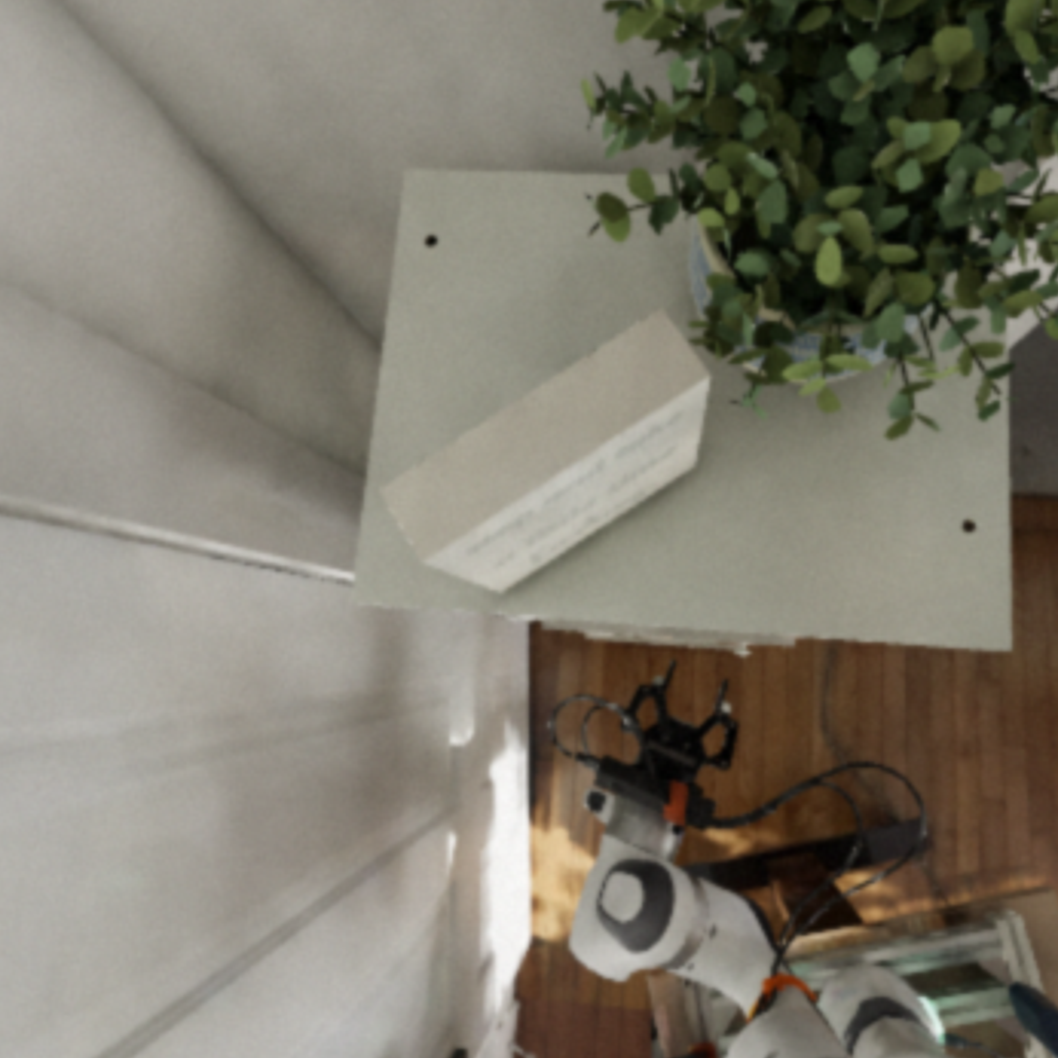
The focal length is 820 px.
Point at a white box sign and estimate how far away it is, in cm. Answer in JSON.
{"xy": [643, 420], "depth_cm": 35.1}
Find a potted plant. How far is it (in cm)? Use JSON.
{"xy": [793, 206], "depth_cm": 35.3}
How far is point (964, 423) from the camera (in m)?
0.512
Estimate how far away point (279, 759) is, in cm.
75.2
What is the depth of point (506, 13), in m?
0.460
